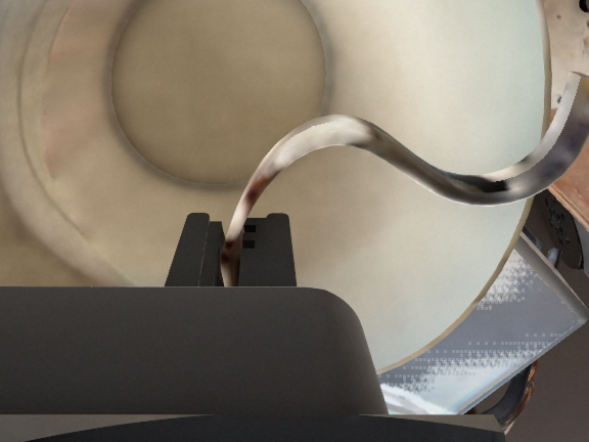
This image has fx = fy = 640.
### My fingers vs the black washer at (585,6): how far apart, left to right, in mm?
right 197 millimeters

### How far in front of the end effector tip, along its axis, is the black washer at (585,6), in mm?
315 millimeters

